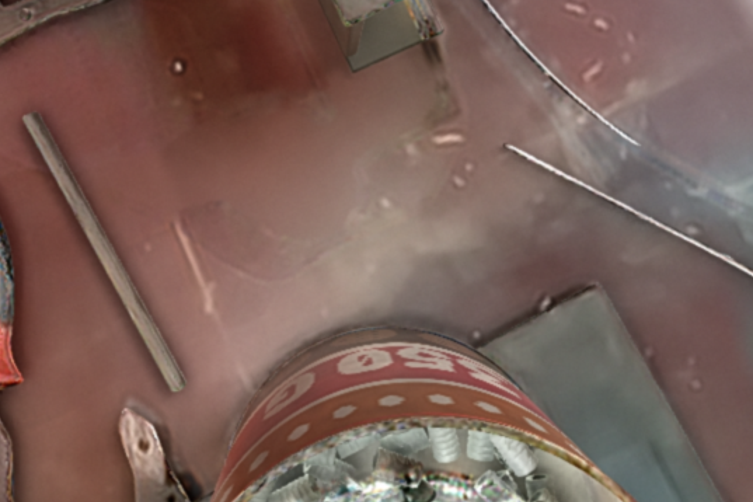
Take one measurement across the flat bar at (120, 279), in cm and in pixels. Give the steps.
Real span ≈ 13.9 cm
Opposite edges: (29, 113), (180, 389)
Apparent span = √((180 − 29)² + (389 − 113)²) = 315 px
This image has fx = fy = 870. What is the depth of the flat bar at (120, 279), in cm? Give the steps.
Distance from the camera = focal length × real span ÷ apparent span = 870 × 13.9 ÷ 315 = 38.4 cm
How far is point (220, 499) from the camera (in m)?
0.25
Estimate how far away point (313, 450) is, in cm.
22.5
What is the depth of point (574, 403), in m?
0.38
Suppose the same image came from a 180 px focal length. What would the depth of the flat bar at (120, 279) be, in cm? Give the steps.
Distance from the camera = focal length × real span ÷ apparent span = 180 × 13.9 ÷ 315 = 7.9 cm
